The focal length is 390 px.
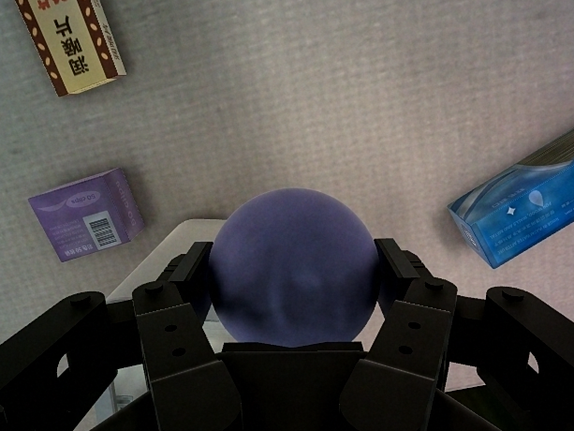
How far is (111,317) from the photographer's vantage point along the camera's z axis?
10.5cm

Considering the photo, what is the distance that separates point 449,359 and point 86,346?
0.097m

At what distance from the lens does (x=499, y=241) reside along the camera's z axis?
1.053 feet

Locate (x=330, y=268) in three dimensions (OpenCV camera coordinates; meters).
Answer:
(0.013, 0.016, 0.117)

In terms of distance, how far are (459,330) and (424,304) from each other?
0.045ft

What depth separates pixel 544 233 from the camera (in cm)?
31.8

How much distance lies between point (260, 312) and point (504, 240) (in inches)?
10.87

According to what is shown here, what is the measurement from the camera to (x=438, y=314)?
0.277 ft

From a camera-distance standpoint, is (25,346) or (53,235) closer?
(25,346)

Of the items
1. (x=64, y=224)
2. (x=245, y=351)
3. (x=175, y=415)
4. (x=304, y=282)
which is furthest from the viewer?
(x=64, y=224)

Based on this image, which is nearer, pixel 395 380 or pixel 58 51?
pixel 395 380

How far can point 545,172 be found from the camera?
12.28 inches

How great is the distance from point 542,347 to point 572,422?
0.015 metres

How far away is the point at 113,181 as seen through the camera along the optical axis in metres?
0.347

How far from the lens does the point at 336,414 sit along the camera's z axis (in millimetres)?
66

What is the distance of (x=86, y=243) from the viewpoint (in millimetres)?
353

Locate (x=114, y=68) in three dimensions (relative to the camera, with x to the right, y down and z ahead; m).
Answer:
(-0.143, -0.122, 0.320)
